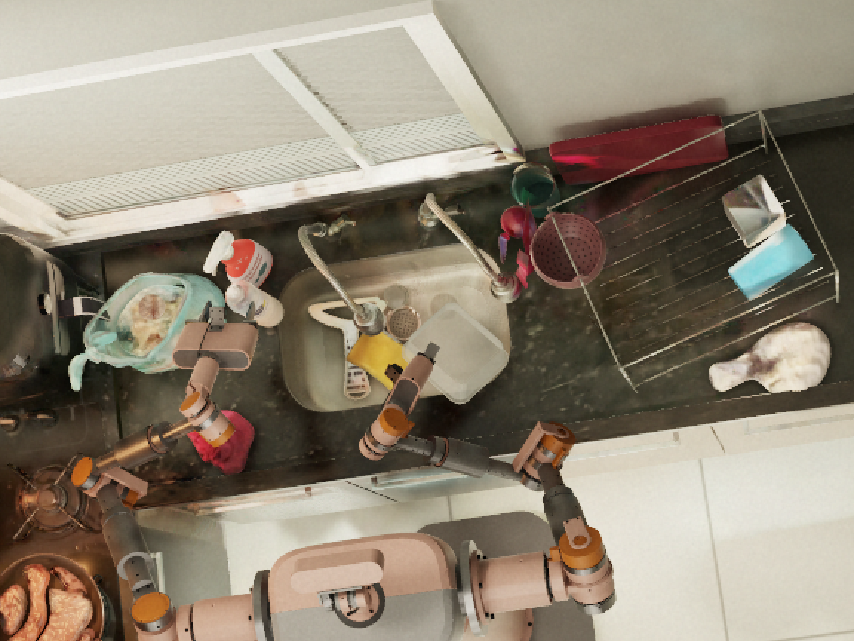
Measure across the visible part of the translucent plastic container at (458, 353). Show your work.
Actual size ≈ 17.2 cm
Edge pixels: (422, 323), (488, 382)
Apparent size = √((488 − 422)² + (382 − 323)²) = 89 px
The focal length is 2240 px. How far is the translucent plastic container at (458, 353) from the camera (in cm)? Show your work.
Distance = focal length × actual size ÷ apparent size = 2240 × 17.2 ÷ 89 = 432.9 cm
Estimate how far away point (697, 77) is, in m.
3.972
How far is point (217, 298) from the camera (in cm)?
448.5
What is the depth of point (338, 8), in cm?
334.6
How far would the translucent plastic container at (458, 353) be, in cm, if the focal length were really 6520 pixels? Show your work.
Distance = focal length × actual size ÷ apparent size = 6520 × 17.2 ÷ 89 = 1260.0 cm
